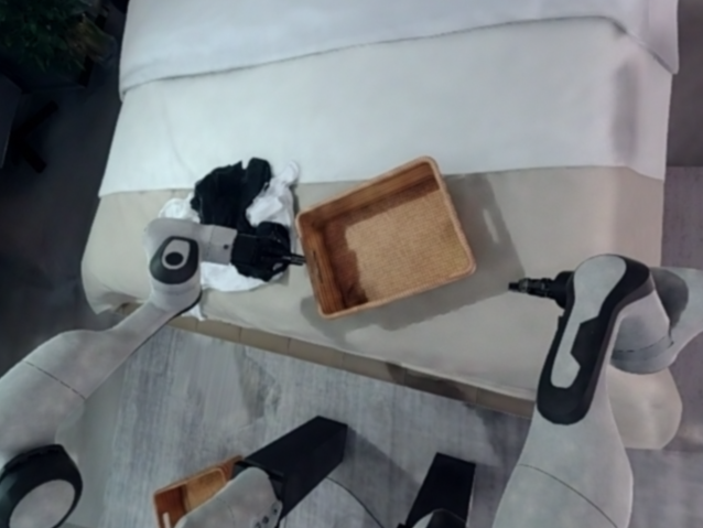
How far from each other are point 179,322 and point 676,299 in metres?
1.606

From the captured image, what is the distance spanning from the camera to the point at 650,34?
2.608 ft

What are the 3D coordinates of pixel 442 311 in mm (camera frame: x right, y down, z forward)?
(240, 122, 887)

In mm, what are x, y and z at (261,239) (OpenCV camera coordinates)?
(-213, -61, 853)

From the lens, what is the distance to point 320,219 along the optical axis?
98.8 cm

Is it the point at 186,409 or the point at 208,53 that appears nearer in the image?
the point at 208,53

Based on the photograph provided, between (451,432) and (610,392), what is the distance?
1.976ft

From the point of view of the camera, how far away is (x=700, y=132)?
1.049 metres

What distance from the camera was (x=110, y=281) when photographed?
1428 millimetres

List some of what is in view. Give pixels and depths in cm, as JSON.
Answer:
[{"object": "light brown basket", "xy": [417, 250], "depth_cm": 90.2}, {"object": "white shirt", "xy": [276, 193], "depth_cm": 108.8}]

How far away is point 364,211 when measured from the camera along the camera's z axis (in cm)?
97.2

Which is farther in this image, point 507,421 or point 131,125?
point 131,125

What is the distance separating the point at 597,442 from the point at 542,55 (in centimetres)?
90.8

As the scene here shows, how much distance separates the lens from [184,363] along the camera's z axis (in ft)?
5.950

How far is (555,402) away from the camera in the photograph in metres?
0.375

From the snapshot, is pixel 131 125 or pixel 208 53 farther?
pixel 131 125

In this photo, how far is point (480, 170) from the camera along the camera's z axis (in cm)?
85.8

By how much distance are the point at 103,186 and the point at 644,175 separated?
190.4 centimetres
